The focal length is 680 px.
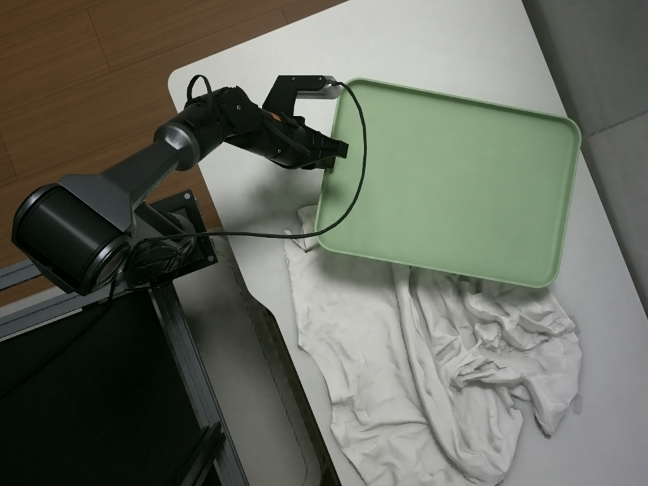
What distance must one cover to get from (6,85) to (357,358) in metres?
1.36

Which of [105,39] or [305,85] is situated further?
[105,39]

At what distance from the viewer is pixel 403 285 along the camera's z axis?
1.07 metres

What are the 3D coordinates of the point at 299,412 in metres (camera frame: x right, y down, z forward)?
(-0.056, 0.382, 1.524)

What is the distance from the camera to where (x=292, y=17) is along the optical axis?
1.87 m

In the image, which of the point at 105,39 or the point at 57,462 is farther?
the point at 105,39

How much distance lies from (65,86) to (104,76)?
110mm

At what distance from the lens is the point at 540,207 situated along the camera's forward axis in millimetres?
1027

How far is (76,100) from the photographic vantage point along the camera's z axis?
6.144 ft

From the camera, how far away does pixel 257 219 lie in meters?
1.12

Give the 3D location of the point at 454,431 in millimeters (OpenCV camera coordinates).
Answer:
(206, 299, 1074)

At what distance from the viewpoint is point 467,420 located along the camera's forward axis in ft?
3.63

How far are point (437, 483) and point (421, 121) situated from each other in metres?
0.58

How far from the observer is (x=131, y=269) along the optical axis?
105.4 cm

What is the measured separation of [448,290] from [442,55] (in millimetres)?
386

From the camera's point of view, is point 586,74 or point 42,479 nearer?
point 586,74

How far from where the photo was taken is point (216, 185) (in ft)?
3.67
